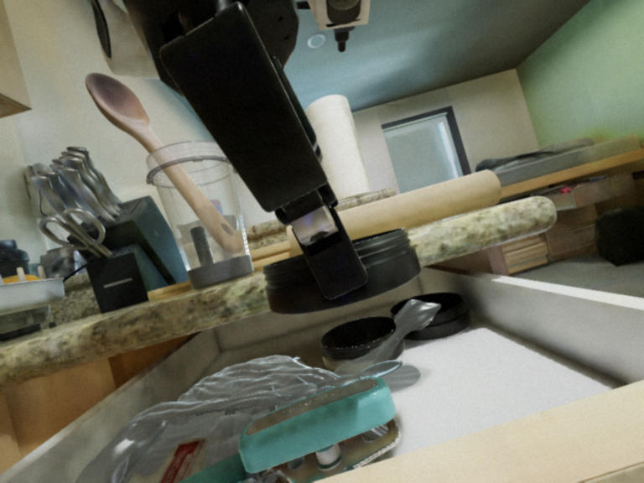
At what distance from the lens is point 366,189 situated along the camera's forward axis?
2.513 ft

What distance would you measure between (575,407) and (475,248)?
0.239 meters

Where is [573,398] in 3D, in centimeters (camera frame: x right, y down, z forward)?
(16.0, 10.0, 18.0)

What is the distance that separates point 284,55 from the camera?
15.5 centimetres

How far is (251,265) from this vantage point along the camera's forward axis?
347 mm

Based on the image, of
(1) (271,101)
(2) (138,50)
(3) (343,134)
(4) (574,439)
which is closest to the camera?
(4) (574,439)

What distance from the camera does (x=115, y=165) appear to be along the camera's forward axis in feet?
5.189

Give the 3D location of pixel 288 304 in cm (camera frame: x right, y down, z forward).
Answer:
(-1.7, 3.2, 14.4)

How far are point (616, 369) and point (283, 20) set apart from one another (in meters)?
0.287

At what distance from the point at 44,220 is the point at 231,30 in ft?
1.959

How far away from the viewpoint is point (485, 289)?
312 mm

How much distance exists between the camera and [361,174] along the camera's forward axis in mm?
765

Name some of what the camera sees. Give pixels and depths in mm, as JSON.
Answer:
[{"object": "red spice packet", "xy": [180, 467], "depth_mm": 215}, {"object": "wooden spoon", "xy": [118, 102], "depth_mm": 400}, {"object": "clear container", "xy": [203, 201], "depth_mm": 311}, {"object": "knife", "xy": [84, 193], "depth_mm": 500}]

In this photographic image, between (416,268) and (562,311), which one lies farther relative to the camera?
(562,311)

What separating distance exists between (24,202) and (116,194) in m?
0.531

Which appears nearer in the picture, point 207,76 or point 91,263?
point 207,76

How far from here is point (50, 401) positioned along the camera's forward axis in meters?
0.298

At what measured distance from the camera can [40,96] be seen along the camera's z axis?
120.8 centimetres
